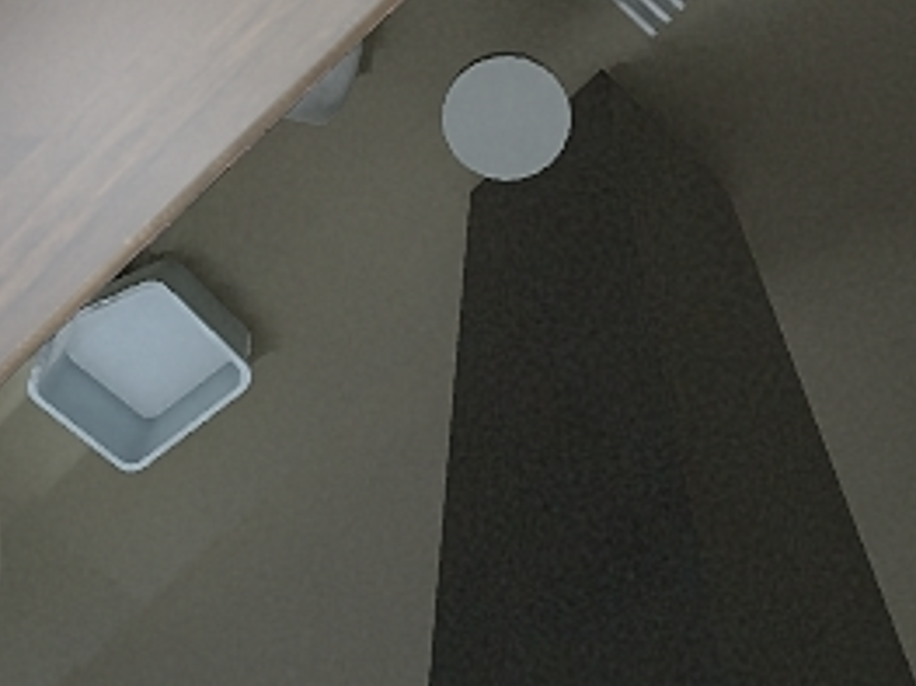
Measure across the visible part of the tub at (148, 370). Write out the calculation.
Real size ~ 14.5 cm
Opposite edges: (76, 435), (215, 296)
Size in the image = sqrt((215 - 76)**2 + (435 - 296)**2) = 197 px
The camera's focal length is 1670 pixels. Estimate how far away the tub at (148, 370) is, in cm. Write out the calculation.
Depth = focal length * real size / size in the image = 1670 * 14.5 / 197 = 122.9 cm
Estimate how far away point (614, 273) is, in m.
0.881
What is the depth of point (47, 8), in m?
0.357
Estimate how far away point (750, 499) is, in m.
0.690
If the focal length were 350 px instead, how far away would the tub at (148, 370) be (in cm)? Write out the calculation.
Depth = focal length * real size / size in the image = 350 * 14.5 / 197 = 25.8 cm
